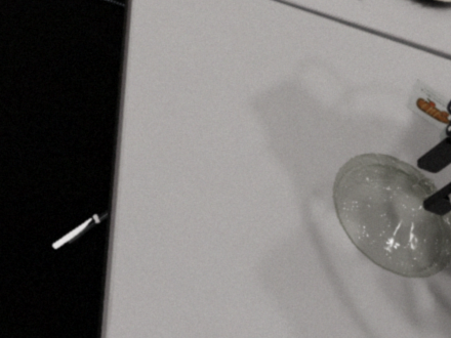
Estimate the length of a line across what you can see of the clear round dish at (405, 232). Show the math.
Actual size ~ 12.1 cm
Endpoints: (357, 155), (433, 276)
Size in the image = sqrt((433 - 357)**2 + (276 - 155)**2) = 143 px
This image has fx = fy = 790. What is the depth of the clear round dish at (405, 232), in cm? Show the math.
Distance from the camera = focal length * actual size / size in the image = 790 * 12.1 / 143 = 66.8 cm
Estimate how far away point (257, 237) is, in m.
0.616
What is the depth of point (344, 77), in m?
0.760
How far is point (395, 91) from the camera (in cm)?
78.1
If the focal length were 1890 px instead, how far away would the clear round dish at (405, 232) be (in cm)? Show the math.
Distance from the camera = focal length * actual size / size in the image = 1890 * 12.1 / 143 = 159.9 cm
